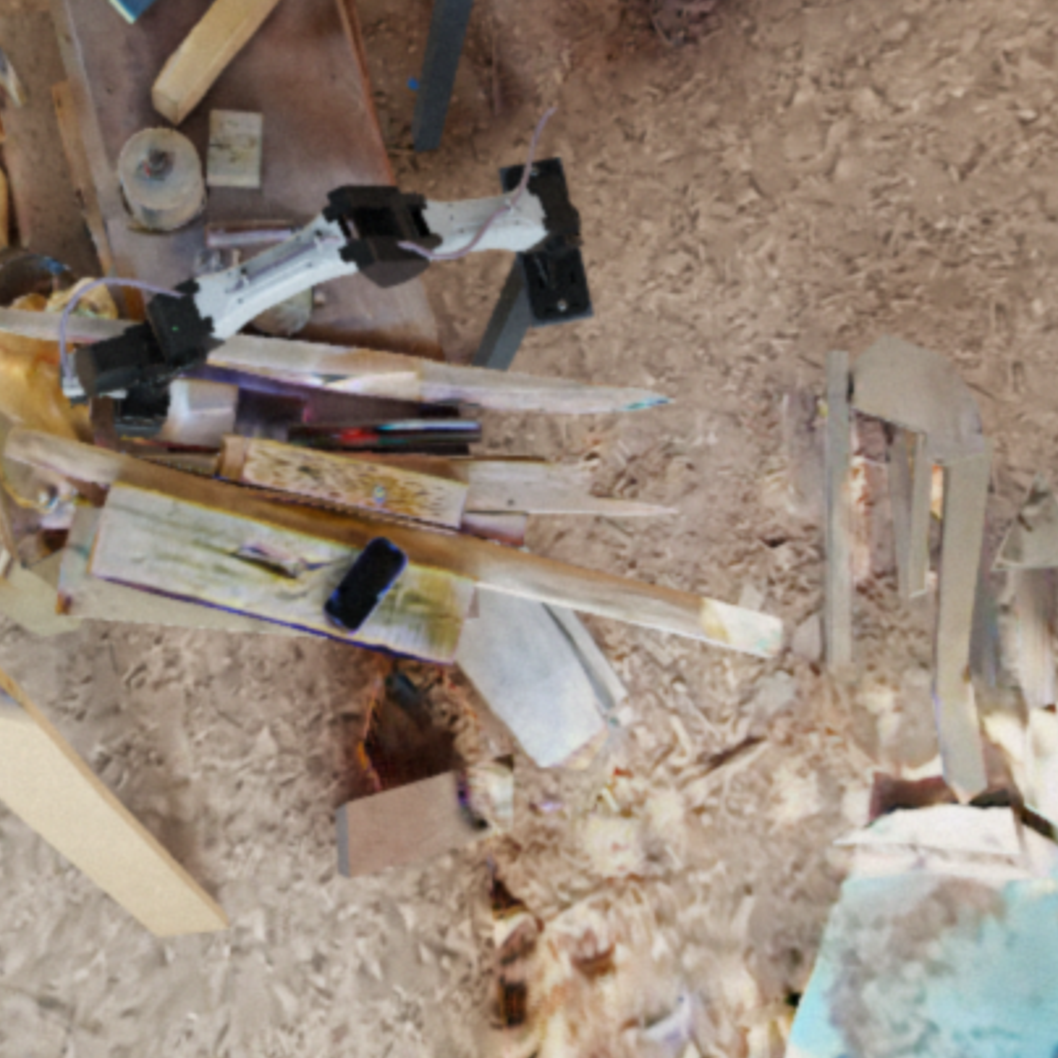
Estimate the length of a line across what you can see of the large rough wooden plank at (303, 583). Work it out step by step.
True span ≈ 45.3 cm
Edges: (97, 528), (463, 627)
Span in the image = √((463 - 97)² + (627 - 528)²) = 379 px
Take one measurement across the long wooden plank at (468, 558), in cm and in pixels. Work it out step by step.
True span ≈ 96.7 cm
Edges: (7, 438), (779, 640)
Span in the image = √((779 - 7)² + (640 - 438)²) = 798 px
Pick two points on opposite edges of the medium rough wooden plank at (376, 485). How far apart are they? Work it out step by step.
True span ≈ 31.2 cm
Edges: (217, 453), (465, 504)
Span in the image = √((465 - 217)² + (504 - 453)²) = 253 px
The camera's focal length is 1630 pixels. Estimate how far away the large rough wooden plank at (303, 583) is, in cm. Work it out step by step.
Distance = focal length · true span / span in the image = 1630 · 45.3 / 379 = 194.8 cm
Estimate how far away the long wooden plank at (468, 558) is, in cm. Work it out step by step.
Distance = focal length · true span / span in the image = 1630 · 96.7 / 798 = 197.5 cm
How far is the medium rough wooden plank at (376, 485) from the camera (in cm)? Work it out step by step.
Distance = focal length · true span / span in the image = 1630 · 31.2 / 253 = 201.0 cm
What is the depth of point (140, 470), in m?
1.977
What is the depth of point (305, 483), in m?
1.989
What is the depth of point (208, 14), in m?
2.047
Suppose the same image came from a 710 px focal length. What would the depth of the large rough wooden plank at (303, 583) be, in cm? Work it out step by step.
Distance = focal length · true span / span in the image = 710 · 45.3 / 379 = 84.9 cm
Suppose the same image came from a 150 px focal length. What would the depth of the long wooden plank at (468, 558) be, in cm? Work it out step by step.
Distance = focal length · true span / span in the image = 150 · 96.7 / 798 = 18.2 cm
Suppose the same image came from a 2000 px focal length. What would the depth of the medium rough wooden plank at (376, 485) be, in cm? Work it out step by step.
Distance = focal length · true span / span in the image = 2000 · 31.2 / 253 = 246.6 cm
